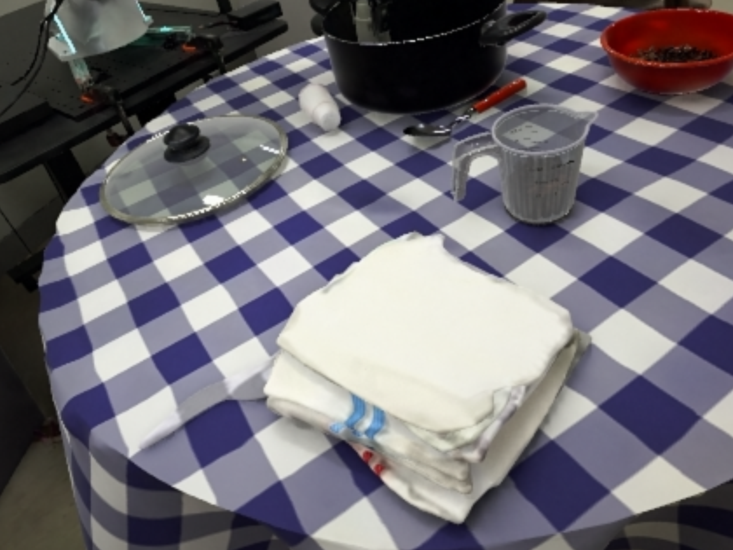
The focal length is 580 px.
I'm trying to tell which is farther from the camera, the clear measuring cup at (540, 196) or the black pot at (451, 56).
the black pot
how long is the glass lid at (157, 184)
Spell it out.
two hundred thirty-eight millimetres
